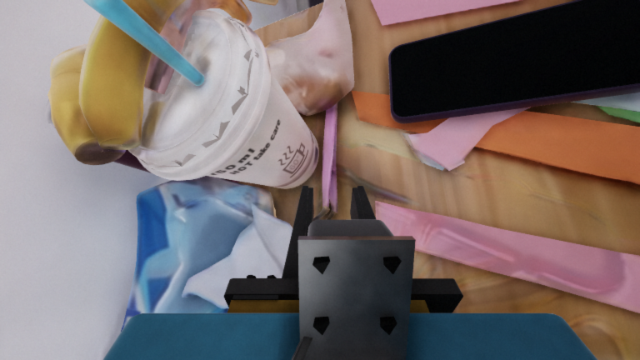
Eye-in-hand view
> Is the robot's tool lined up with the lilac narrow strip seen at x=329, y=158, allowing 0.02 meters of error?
yes
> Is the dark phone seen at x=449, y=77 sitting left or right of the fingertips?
I'm going with right.
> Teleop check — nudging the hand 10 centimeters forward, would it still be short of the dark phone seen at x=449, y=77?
no
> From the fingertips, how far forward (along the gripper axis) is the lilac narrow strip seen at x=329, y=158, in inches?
1.6 inches.
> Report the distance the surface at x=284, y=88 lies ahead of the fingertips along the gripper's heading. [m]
0.090 meters more.
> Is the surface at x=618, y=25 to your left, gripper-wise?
no
